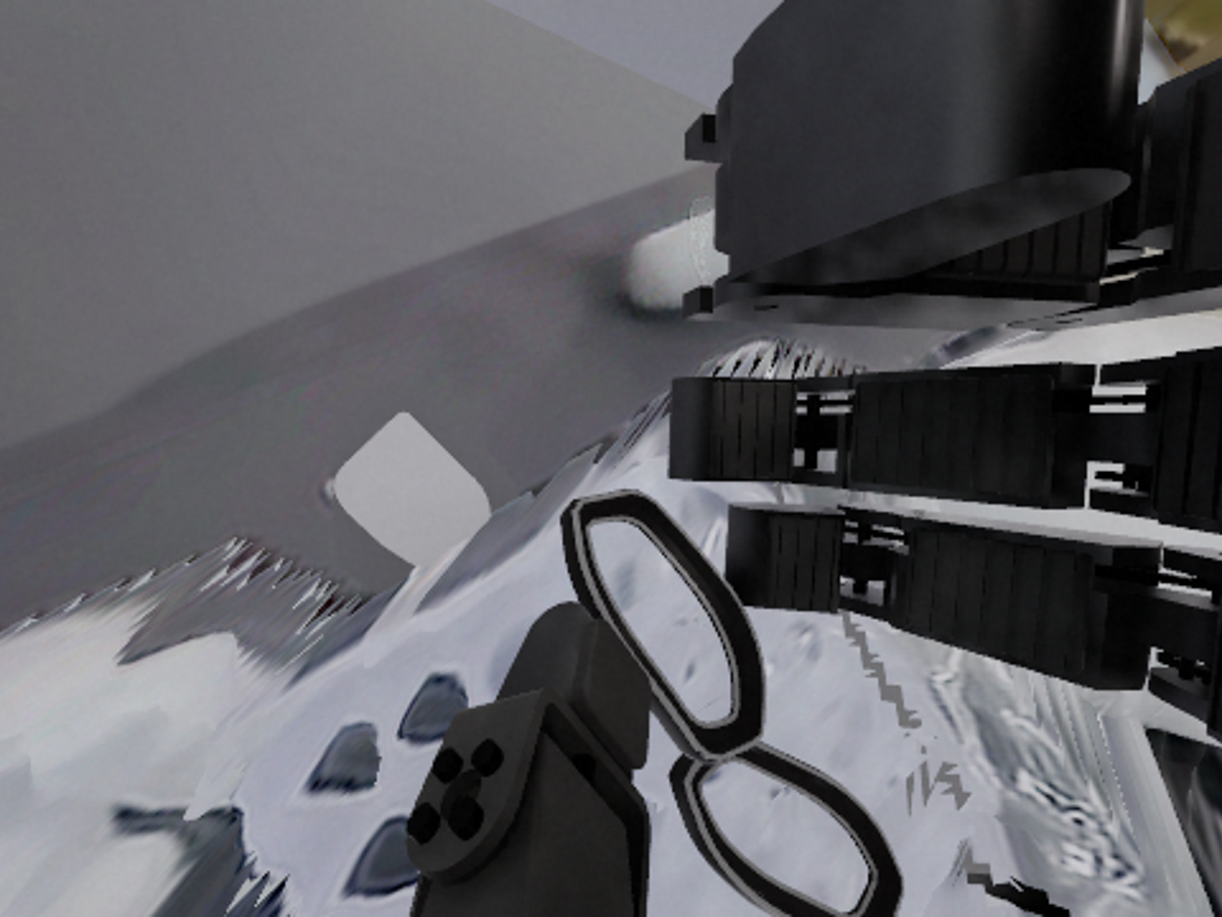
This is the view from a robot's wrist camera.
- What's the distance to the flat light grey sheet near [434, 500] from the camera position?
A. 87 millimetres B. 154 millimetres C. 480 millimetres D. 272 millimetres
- B
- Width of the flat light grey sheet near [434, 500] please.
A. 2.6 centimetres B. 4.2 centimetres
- B
